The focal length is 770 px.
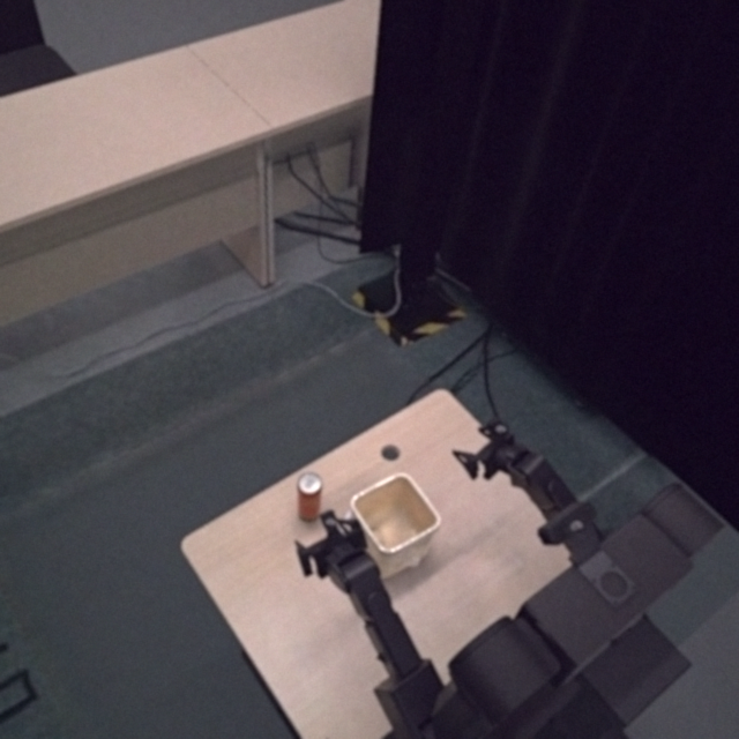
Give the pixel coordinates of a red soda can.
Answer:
[314, 494]

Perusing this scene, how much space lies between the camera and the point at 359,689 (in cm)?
158.9

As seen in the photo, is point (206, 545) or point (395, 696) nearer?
point (395, 696)

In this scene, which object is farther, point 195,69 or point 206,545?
point 195,69

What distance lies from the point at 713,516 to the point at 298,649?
87.9 cm

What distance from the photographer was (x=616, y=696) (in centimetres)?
116.0

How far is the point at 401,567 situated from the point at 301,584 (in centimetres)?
22.6

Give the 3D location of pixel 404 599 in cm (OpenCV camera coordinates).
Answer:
(7.8, 51.3, 171.6)

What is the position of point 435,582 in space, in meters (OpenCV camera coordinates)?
(0.150, 0.483, 1.747)

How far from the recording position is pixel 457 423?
6.652 ft

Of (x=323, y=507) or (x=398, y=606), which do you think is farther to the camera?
(x=323, y=507)

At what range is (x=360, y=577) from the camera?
1.405 m

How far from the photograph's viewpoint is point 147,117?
255.4cm

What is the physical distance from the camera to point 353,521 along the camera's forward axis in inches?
60.32

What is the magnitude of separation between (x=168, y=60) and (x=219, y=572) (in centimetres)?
192.4

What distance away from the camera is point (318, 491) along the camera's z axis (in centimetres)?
171.1

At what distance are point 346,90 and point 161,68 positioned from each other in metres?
0.665

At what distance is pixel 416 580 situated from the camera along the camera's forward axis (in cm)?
174.7
